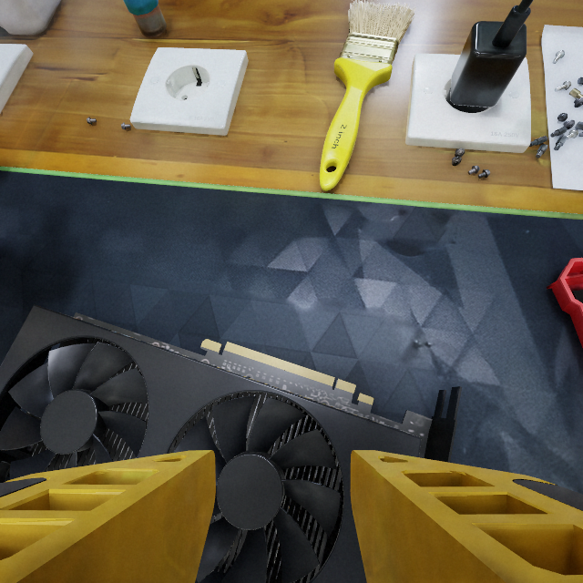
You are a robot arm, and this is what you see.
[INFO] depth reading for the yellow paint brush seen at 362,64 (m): 0.261
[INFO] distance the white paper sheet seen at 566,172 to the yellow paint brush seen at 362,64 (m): 0.172
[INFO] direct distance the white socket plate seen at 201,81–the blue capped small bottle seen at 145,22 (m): 0.081
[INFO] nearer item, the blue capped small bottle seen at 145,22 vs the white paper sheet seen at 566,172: white paper sheet
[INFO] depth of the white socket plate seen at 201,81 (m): 0.293
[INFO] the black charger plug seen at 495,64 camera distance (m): 0.205
